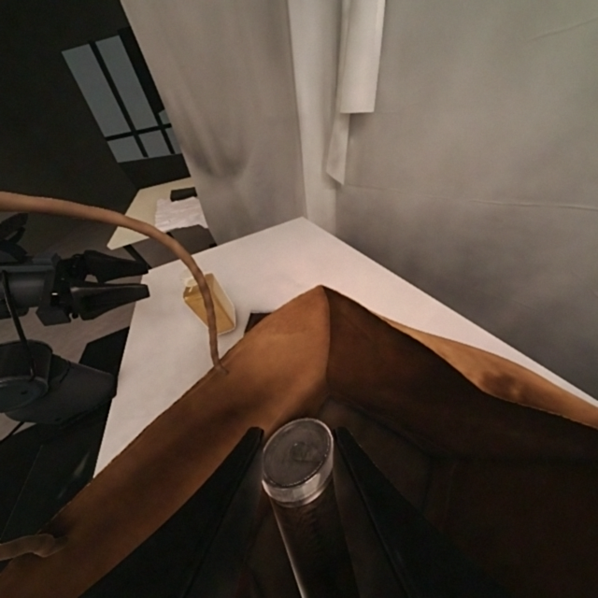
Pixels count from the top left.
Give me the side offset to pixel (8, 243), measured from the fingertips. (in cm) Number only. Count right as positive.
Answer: -35
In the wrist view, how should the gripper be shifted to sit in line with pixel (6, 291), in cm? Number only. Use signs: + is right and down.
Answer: (-34, -8)
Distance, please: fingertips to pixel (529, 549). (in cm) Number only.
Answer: 15
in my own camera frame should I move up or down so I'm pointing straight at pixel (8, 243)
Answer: up
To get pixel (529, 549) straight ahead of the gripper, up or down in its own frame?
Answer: down
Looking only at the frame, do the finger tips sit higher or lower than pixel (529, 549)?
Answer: higher
